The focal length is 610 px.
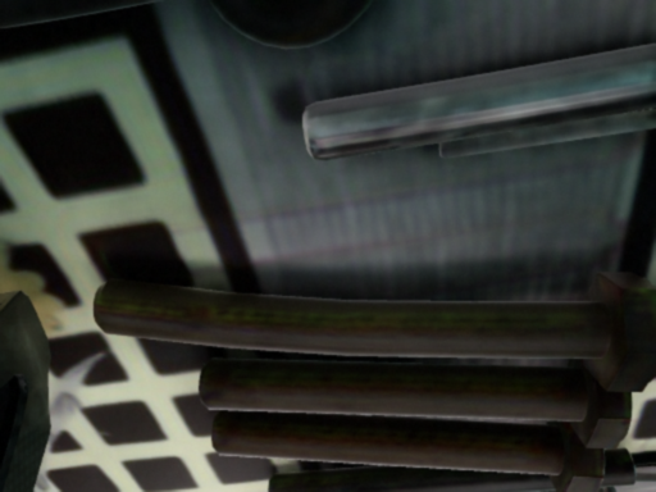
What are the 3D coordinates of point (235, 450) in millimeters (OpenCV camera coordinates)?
(-18, 39, 116)

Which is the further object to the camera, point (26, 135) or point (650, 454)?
point (650, 454)

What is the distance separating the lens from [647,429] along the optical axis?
126 millimetres

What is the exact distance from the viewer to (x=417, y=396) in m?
0.102

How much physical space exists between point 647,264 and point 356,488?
7.5 centimetres

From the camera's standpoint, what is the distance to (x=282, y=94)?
7.6cm

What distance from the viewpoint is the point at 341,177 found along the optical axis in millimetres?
84

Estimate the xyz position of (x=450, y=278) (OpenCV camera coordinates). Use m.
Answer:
(0.019, 0.005, 0.097)

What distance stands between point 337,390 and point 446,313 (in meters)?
0.024

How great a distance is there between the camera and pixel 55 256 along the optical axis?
9.6 centimetres

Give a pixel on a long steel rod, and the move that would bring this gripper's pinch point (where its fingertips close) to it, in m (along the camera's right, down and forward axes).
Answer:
[555, 82], offset (0.022, -0.030, -0.024)

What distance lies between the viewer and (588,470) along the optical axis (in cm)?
10.8

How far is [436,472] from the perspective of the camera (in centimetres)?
13.0

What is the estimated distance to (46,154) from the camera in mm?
82

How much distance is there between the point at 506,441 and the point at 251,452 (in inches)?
1.88

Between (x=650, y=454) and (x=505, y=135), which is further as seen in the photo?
(x=650, y=454)

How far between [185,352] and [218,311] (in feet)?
0.076
